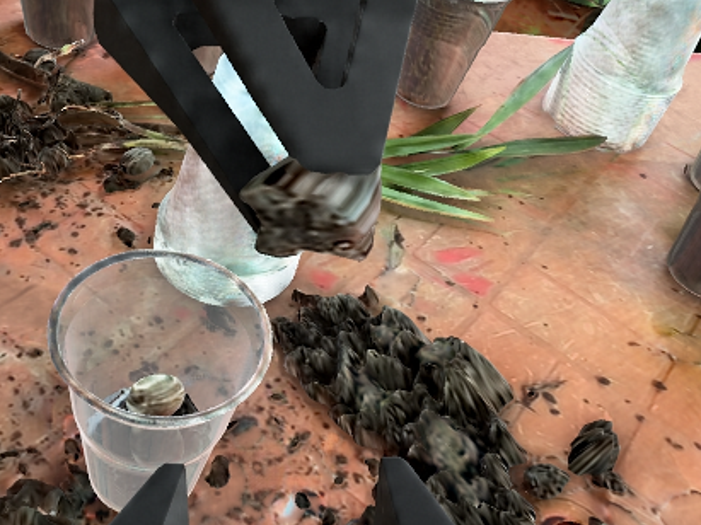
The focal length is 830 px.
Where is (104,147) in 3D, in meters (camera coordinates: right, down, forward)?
(-0.133, -0.062, 0.441)

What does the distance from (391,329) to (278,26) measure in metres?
0.25

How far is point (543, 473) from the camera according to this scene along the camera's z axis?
0.36 metres

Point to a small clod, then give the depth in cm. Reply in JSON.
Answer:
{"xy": [347, 225], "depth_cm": 14.9}

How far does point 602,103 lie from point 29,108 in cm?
35.9

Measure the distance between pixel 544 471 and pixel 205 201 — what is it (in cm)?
18.8

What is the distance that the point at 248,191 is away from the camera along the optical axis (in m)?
0.14

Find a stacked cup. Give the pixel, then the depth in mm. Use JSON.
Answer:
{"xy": [616, 45], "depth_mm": 542}

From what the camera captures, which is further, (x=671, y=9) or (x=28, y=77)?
(x=671, y=9)

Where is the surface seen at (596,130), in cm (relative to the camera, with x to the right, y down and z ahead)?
(16.2, -8.8, 56.9)

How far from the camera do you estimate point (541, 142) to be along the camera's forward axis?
0.53 metres

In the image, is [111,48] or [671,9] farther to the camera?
[671,9]

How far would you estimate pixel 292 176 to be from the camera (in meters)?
0.14

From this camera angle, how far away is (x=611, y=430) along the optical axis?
0.40 m

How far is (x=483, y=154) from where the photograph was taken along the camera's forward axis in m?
0.49

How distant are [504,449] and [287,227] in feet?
0.82

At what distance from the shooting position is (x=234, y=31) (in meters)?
0.15

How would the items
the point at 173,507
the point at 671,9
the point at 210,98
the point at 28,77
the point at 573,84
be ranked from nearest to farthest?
the point at 173,507 < the point at 210,98 < the point at 28,77 < the point at 671,9 < the point at 573,84

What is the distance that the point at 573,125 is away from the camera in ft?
1.89
